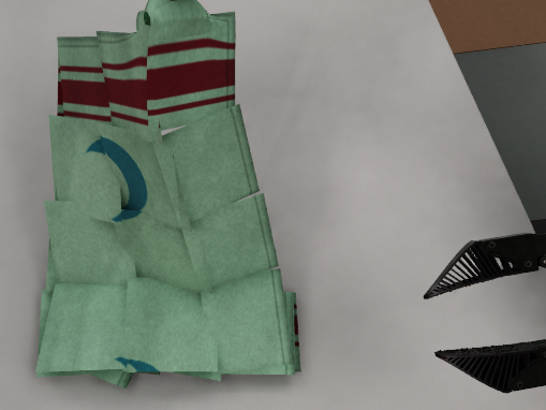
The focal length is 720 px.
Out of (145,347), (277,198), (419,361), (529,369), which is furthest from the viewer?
(277,198)

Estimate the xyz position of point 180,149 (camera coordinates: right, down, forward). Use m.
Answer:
(-0.070, -0.042, 0.555)

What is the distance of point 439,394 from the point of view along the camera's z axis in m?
0.65

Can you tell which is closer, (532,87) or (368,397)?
(368,397)

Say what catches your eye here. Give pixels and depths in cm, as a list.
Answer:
- hand towel [193, 282]: 64.5 cm

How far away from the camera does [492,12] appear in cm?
213.8

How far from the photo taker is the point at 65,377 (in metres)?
0.64

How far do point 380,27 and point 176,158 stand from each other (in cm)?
46.1

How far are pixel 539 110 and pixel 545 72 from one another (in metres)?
0.15

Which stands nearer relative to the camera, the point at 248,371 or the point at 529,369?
the point at 529,369

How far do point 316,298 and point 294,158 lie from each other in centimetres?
17.3

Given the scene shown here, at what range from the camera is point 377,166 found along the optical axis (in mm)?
792

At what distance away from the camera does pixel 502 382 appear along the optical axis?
461 millimetres

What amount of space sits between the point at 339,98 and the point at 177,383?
0.39 meters

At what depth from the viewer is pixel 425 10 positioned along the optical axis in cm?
94.3

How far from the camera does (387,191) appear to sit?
774mm

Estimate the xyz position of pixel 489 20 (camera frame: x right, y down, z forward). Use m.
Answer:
(0.637, -0.541, 2.116)

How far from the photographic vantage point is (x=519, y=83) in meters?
1.98
